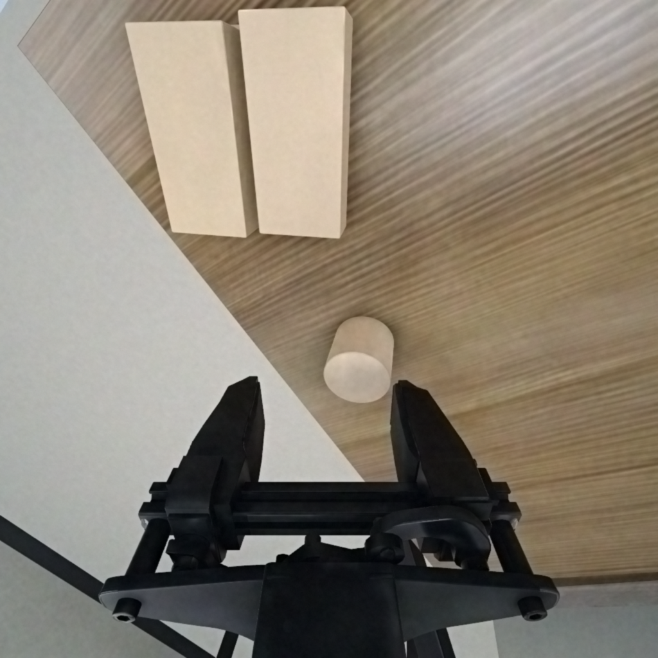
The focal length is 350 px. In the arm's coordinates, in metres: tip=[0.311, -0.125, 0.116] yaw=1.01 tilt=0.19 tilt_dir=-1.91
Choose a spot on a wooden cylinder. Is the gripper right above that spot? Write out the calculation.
Wooden cylinder: pixel (366, 379)
Spot straight below the gripper: (336, 369)
Offset right in the image ≈ 0.013 m
Offset up in the image ≈ -0.004 m
Image right, in the arm's axes = (cos(yaw), sin(yaw)) = (cos(1.01), sin(1.01)) = (0.532, 0.847)
Image up, in the arm's axes = (-sin(yaw), cos(yaw)) = (-0.847, 0.532)
Move = offset right * image right + offset up * image up = 0.013 * (0.532, 0.847) + (-0.004) * (-0.847, 0.532) = (0.010, 0.009) m
Target = tip + move = (0.311, -0.125) + (0.010, 0.009) = (0.321, -0.116) m
Distance to move = sqrt(0.010^2 + 0.009^2) = 0.013 m
Lined up (within 0.02 m)? 0.013 < 0.02, so yes
